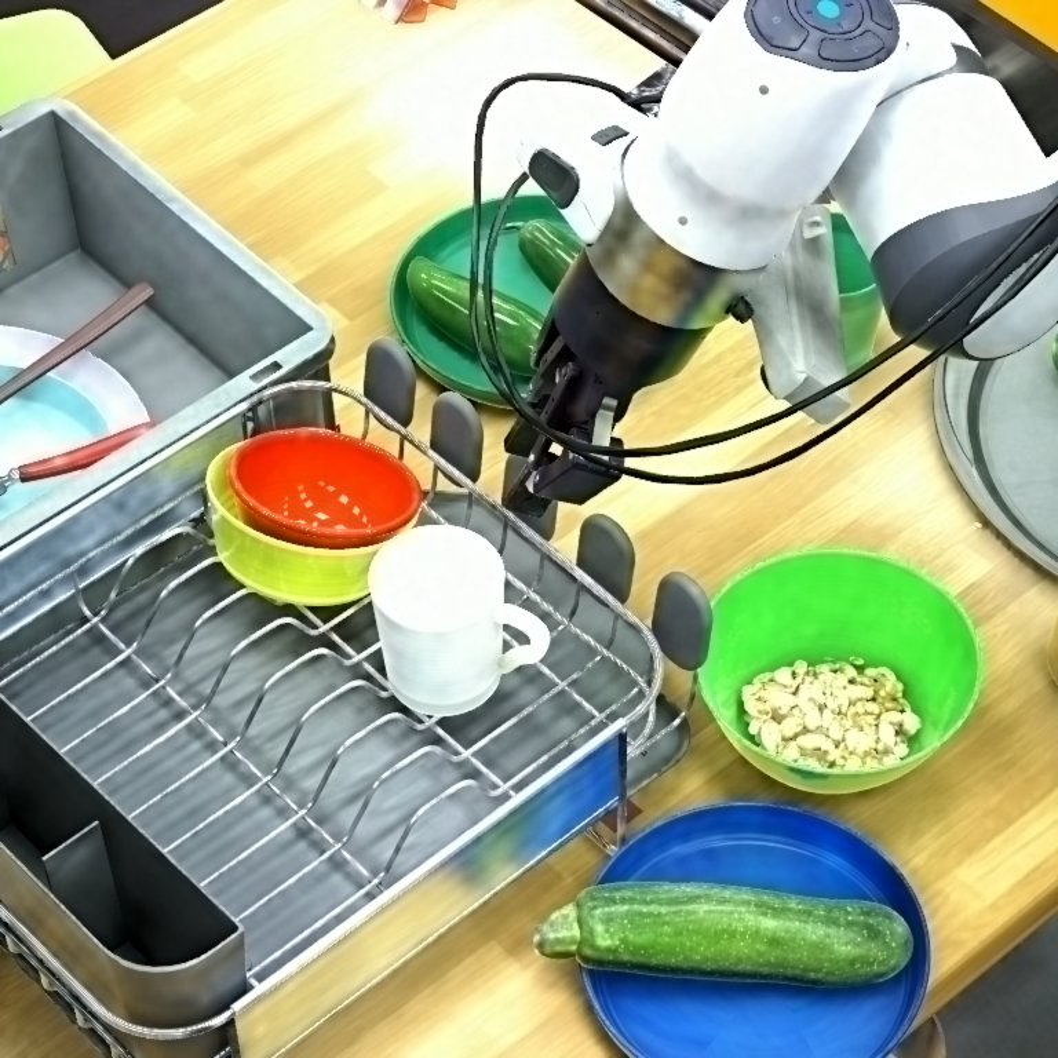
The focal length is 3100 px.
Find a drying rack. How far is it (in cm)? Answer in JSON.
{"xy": [254, 1018], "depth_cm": 151.0}
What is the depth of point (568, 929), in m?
1.610
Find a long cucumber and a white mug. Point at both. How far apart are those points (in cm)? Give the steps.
Long cucumber: at (711, 925), depth ≈ 160.2 cm
White mug: at (438, 587), depth ≈ 170.8 cm
Gap in the image plane ≈ 22.4 cm
Depth gap = 170.8 - 160.2 = 10.6 cm
Straight-line distance = √(gap in the image plane² + depth gap²) = √(22.4² + 10.6²) = 24.8 cm
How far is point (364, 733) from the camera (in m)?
1.651
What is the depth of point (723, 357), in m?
1.948
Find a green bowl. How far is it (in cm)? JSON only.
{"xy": [875, 594], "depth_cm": 175.4}
